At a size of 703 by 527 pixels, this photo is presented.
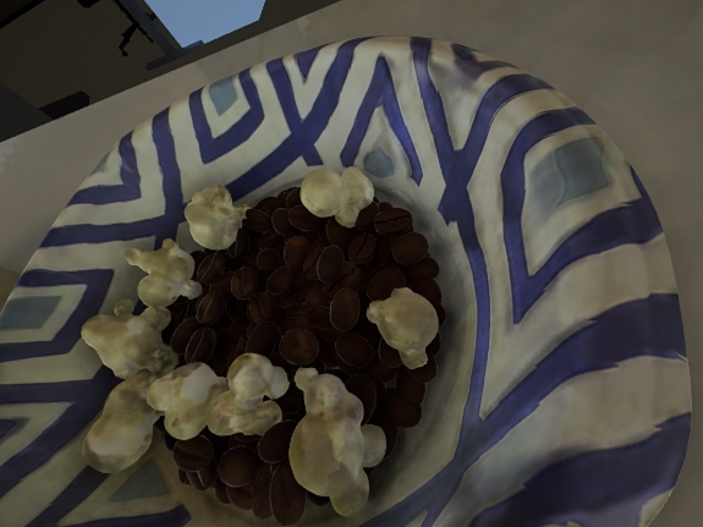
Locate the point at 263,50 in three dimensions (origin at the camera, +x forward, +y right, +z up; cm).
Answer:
(17.8, -5.0, 12.2)

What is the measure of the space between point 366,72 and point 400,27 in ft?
0.280

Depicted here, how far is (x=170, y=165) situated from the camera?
105 mm

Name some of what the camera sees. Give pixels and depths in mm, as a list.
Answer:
- coffee bean (328, 265): 80 mm

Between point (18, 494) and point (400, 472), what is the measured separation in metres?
0.081

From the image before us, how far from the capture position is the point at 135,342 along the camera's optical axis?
0.083 metres

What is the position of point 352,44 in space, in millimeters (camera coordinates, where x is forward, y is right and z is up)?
(78, 0, 55)

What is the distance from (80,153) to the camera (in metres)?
0.209

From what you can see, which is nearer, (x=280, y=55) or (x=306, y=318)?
(x=306, y=318)

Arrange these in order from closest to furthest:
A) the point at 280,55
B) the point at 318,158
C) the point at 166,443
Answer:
the point at 166,443 → the point at 318,158 → the point at 280,55

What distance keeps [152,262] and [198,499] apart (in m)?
0.066

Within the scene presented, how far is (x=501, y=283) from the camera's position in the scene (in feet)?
0.182

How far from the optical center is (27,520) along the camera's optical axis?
2.46 inches

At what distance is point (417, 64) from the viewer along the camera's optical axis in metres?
0.067

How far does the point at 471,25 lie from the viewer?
0.122 meters

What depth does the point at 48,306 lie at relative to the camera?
8.9 centimetres

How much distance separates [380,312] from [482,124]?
0.041m

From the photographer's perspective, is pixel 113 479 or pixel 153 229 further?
pixel 153 229
